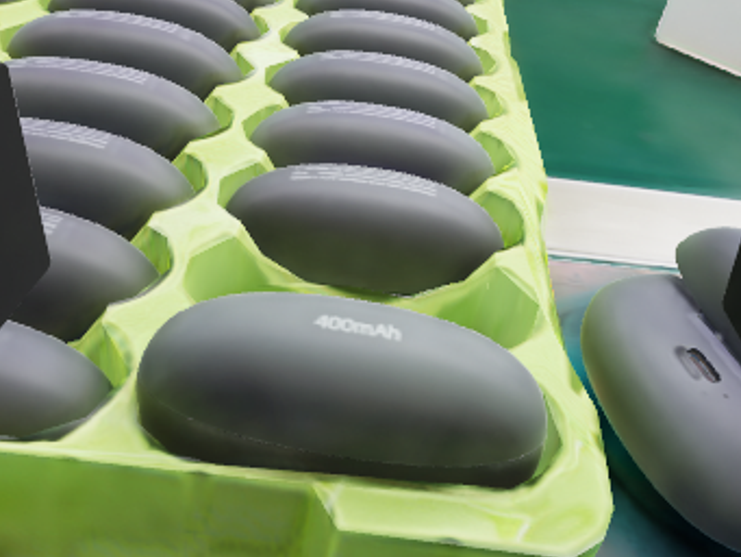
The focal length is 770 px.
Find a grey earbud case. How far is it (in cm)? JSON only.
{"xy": [355, 377], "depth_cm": 11.5}
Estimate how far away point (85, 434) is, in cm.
12.0
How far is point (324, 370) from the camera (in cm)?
11.5
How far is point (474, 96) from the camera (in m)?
0.230
